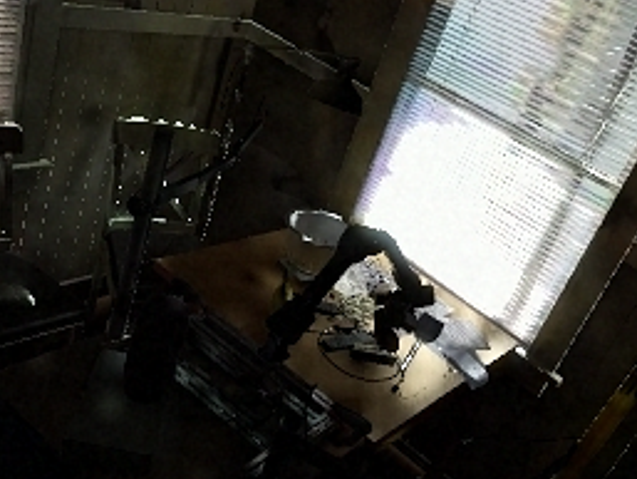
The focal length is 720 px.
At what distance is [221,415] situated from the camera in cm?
165.3

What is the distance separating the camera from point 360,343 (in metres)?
2.141

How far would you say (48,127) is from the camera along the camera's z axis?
261.6 centimetres

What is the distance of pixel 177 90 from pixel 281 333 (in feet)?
4.971

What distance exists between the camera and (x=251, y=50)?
2.816m

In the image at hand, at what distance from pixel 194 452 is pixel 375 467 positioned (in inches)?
57.19

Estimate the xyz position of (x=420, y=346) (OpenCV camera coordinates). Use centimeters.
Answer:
(32.2, 33.7, 224.2)

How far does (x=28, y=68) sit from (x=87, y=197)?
0.632 meters

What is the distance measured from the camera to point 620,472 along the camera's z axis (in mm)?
2369

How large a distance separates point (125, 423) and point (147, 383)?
91 mm

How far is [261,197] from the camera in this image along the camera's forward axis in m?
3.212

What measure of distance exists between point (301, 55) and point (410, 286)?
53.38 inches

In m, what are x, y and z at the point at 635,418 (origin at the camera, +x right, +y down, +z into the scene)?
(1.068, 0.601, 2.332)

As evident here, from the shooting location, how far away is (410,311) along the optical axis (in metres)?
2.045

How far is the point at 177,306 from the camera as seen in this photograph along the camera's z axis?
155.6 centimetres

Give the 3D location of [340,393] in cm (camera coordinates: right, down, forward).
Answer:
(6.3, 42.3, 196.5)

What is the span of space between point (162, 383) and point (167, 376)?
0.71 inches

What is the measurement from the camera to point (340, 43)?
9.213 feet
